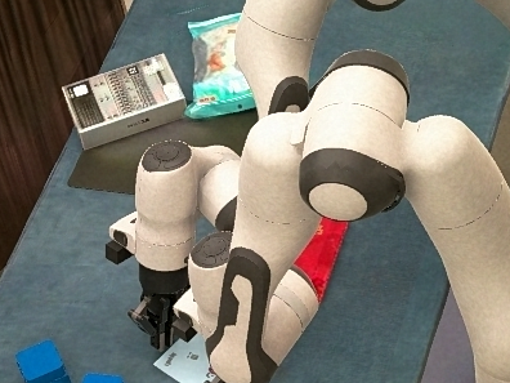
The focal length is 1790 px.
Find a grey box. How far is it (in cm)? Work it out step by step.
Location: (120, 115)
Edges: (72, 118), (178, 83)
Apparent span = √((178 - 72)² + (118 - 83)²) = 112 px
Physical span ≈ 19.0 cm
Depth = focal length × physical span / apparent span = 1790 × 19.0 / 112 = 303.7 cm
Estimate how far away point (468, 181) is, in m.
2.045
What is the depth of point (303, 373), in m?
2.651
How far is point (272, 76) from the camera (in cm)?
244.3
